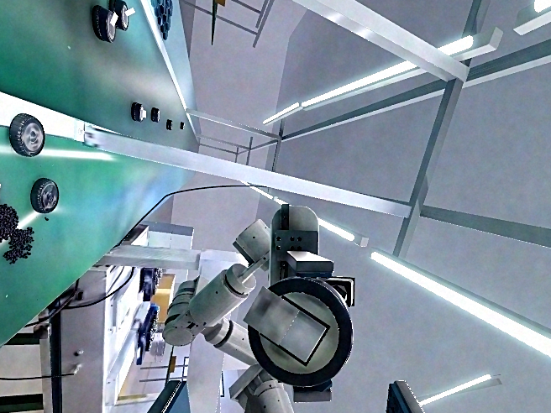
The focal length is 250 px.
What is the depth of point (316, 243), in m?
0.217
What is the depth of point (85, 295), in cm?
73.2
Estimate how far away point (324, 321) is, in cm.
11.9
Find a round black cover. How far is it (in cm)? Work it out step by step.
Pixel: (43, 192)
Opposite edges: (44, 178), (44, 213)
Span in pixels = 213 - 178 = 35 px
Physical span ≈ 5.4 cm
Depth = focal length × physical span / span in pixels = 250 × 5.4 / 35 = 38.6 cm
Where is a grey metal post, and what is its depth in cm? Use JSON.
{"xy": [121, 142], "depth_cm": 50.2}
